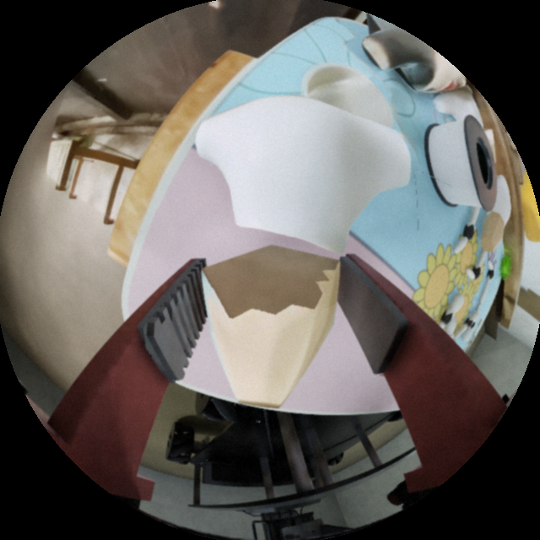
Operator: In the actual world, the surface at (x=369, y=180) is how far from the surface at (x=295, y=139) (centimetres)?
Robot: Around 2.4 centimeters.
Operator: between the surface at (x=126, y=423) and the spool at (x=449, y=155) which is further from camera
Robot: The spool at (x=449, y=155) is deeper.
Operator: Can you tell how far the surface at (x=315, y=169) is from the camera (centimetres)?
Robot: Roughly 4.6 centimeters.
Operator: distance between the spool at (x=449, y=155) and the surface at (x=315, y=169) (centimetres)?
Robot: I'd say 14.4 centimeters.
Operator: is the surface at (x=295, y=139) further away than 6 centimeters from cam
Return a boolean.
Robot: False
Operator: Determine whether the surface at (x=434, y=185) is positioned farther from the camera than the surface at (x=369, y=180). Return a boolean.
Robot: True
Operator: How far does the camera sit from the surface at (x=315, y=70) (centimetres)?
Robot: Estimated at 7.3 centimeters.
